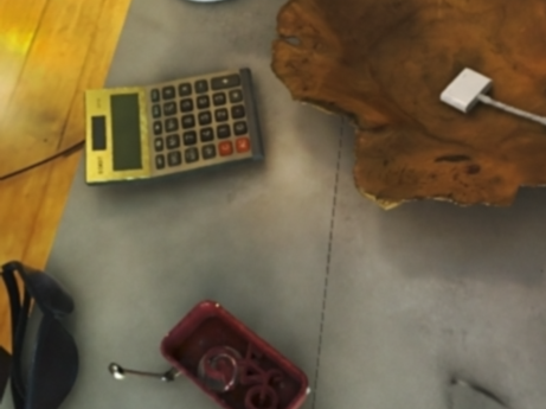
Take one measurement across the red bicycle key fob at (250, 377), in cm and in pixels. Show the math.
True size ≈ 5.3 cm
Opposite edges: (207, 352), (277, 393)
Size in pixels = √((277 − 207)² + (393 − 352)²) = 81 px
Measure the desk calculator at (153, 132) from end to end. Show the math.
True size ≈ 14.1 cm
Opposite edges: (85, 142), (257, 117)
Size in pixels = √((257 − 85)² + (142 − 117)²) = 174 px
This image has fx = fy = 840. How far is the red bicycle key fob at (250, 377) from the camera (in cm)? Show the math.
Distance from the camera = focal length × true size ÷ size in pixels = 840 × 5.3 ÷ 81 = 55.0 cm
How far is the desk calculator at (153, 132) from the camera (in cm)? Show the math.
Distance from the camera = focal length × true size ÷ size in pixels = 840 × 14.1 ÷ 174 = 68.1 cm
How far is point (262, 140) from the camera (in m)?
0.71
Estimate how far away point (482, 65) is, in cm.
71.6
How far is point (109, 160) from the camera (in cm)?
67.8
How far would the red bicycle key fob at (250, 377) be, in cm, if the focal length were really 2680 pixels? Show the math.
Distance from the camera = focal length × true size ÷ size in pixels = 2680 × 5.3 ÷ 81 = 175.4 cm
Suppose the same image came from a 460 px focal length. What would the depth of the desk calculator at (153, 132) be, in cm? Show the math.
Distance from the camera = focal length × true size ÷ size in pixels = 460 × 14.1 ÷ 174 = 37.3 cm
